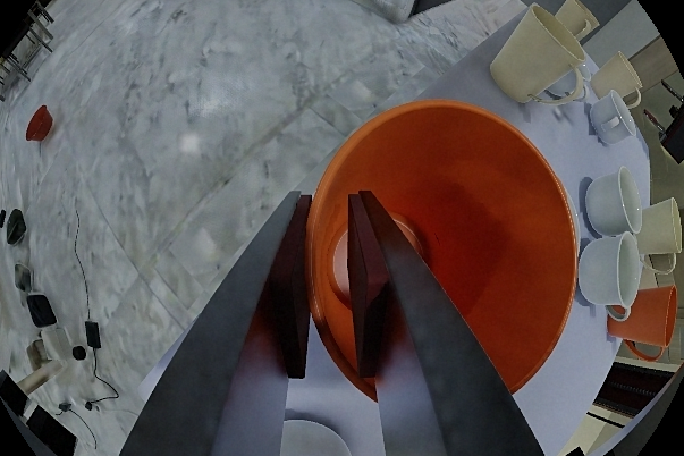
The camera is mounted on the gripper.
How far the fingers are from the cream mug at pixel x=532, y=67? 28.8 cm
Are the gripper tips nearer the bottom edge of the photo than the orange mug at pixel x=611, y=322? no
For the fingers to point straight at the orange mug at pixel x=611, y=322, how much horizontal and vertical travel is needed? 38.7 cm right, then 16.8 cm down
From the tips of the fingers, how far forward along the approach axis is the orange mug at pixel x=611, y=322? 5.3 cm
